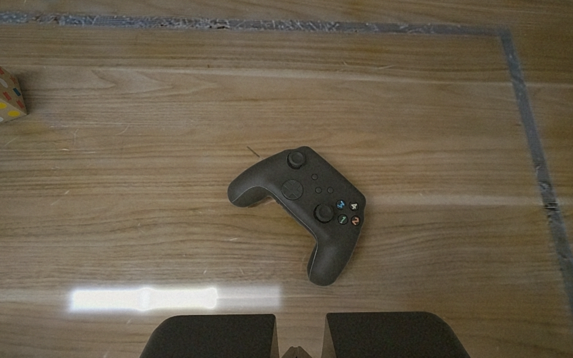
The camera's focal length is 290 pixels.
**between the black game controller at pixel 336,221 and the point at 50,22 which is further from camera**
point at 50,22

**How far does the camera sit from the point at 69,280, in centimetres? A rough figure will do.**
31

**What depth would a depth sensor at the camera report for the point at 220,139, in centimetres? A rough figure will do.**
36

**Verify: the point at 341,73 has smaller depth from the camera than the point at 469,264. Reply YES or NO.**
NO

